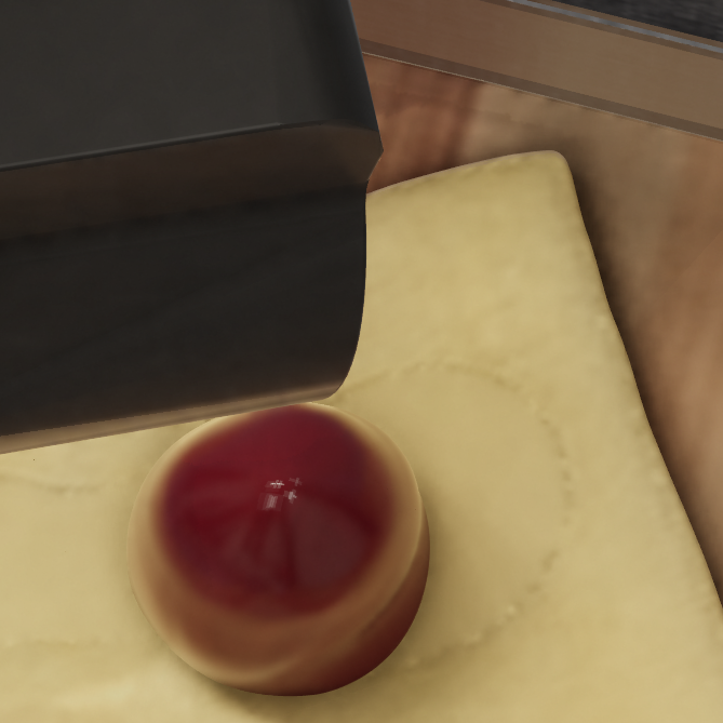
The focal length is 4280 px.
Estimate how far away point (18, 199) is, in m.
0.367
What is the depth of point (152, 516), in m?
0.567
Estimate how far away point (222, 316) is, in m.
0.389
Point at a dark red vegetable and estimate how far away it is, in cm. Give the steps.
Location: (273, 593)
Edges: (128, 579), (428, 529)
Size in the image = sqrt((428 - 128)^2 + (579 - 529)^2) = 304 px
Actual size ≈ 4.1 cm
Depth = focal length * actual size / size in the image = 4280 * 4.1 / 304 = 57.7 cm
